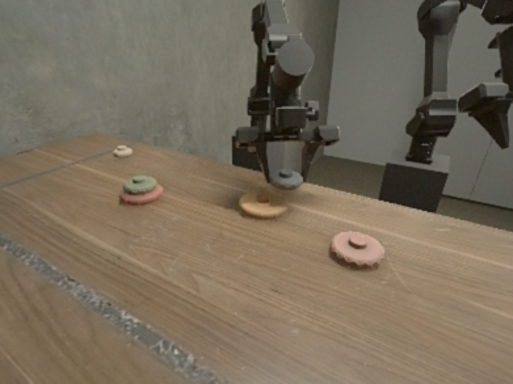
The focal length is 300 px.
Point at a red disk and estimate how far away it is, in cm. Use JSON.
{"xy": [131, 198], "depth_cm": 58.4}
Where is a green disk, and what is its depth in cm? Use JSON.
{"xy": [143, 188], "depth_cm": 58.7}
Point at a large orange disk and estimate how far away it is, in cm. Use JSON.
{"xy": [247, 206], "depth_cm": 54.9}
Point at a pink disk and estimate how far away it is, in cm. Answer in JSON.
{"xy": [364, 249], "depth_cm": 43.1}
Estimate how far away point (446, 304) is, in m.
0.36
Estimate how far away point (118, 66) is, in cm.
109.6
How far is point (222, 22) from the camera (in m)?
1.50
